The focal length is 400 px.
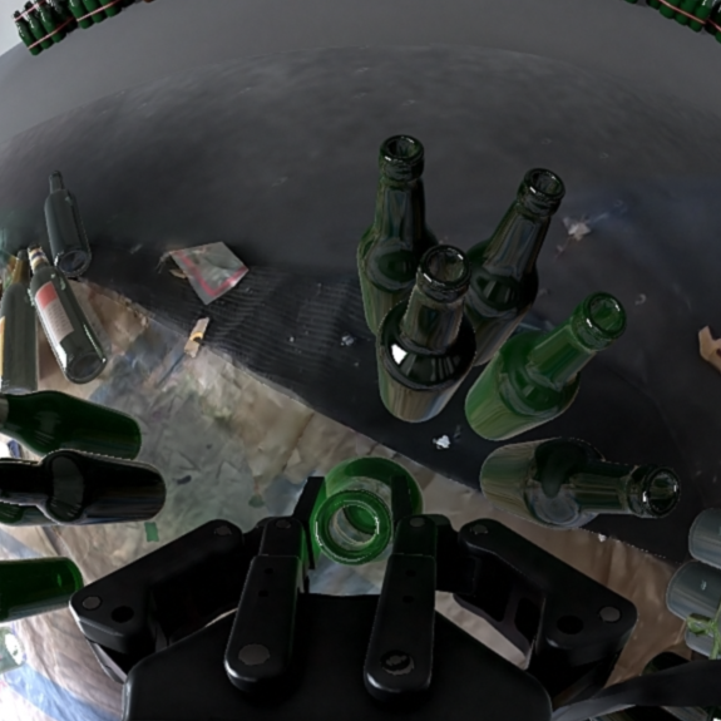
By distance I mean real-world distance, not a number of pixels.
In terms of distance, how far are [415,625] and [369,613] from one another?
15 millimetres

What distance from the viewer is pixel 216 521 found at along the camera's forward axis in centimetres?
11.0

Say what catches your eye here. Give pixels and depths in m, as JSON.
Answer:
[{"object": "dark glass bottle", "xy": [538, 470], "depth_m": 0.245}]

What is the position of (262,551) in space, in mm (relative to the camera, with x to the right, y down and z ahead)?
(-27, 51, 96)

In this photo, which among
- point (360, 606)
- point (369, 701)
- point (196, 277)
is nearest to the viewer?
point (369, 701)

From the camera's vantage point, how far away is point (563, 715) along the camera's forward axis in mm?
68

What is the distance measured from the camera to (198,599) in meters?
0.101

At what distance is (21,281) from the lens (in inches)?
18.31

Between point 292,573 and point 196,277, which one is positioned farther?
point 196,277

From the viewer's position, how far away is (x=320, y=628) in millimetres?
70

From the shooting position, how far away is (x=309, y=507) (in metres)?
0.129

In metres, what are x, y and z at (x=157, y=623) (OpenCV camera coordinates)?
(-0.051, 0.065, 0.074)

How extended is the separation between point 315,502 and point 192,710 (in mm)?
90

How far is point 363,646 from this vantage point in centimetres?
6.5

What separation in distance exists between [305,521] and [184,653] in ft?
0.210

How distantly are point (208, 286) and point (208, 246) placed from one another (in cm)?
6.3

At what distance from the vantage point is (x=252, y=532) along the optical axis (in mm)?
117

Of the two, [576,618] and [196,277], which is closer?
[576,618]
